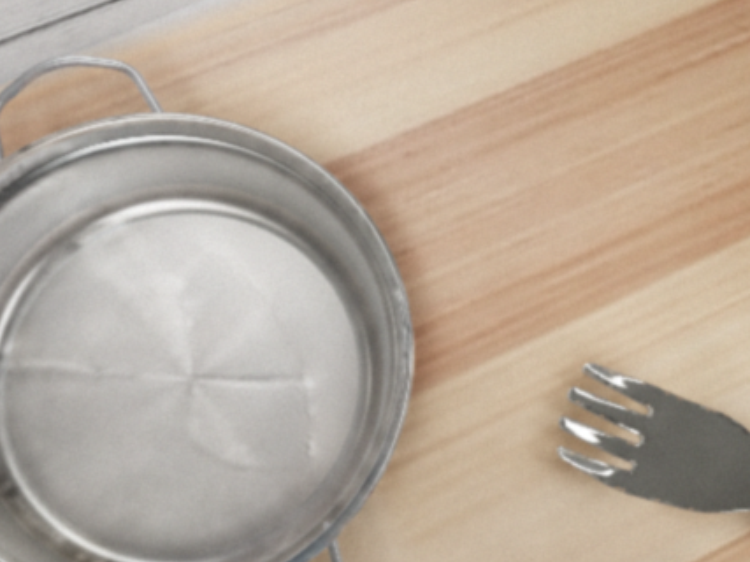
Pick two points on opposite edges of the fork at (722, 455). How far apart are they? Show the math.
Actual size ≈ 2.2 cm
Endpoints: (702, 512), (735, 420)
Size in the image = √((735 − 702)² + (512 − 420)²) = 98 px
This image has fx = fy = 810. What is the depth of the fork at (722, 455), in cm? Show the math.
Depth = focal length × actual size ÷ size in the image = 810 × 2.2 ÷ 98 = 18.2 cm
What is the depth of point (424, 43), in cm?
20.5
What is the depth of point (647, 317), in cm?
19.2
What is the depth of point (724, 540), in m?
0.180
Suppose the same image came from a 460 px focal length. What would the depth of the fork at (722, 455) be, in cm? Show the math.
Depth = focal length × actual size ÷ size in the image = 460 × 2.2 ÷ 98 = 10.3 cm
